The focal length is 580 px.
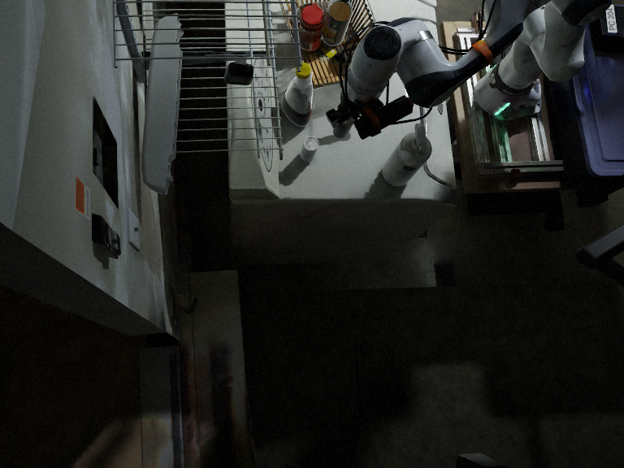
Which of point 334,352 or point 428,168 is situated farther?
point 334,352

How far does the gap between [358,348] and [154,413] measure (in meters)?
0.858

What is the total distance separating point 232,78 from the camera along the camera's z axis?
3.125 ft

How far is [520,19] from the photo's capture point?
44.36 inches

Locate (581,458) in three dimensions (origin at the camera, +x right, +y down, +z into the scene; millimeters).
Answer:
(1145, 955, 2455)

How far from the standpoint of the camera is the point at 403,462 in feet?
7.720

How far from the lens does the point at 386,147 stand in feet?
5.510

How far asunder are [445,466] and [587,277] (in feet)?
3.549

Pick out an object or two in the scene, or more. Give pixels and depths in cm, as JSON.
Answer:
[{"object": "container", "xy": [332, 32], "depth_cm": 165.3}, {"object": "small black box", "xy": [244, 73], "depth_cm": 93.8}, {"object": "white spray bottle", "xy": [401, 171], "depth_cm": 154.0}]

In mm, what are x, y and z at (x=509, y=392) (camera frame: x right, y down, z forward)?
(847, 682, 2482)

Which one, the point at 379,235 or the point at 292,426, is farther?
the point at 292,426

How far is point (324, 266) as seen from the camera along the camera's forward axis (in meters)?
2.506

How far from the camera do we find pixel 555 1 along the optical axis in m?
1.228

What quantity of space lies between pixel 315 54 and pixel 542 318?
1.620m

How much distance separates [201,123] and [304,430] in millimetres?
1395

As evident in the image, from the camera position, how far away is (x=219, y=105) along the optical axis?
2.622 m

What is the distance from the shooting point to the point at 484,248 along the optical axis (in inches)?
103.44

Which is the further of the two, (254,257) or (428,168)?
(254,257)
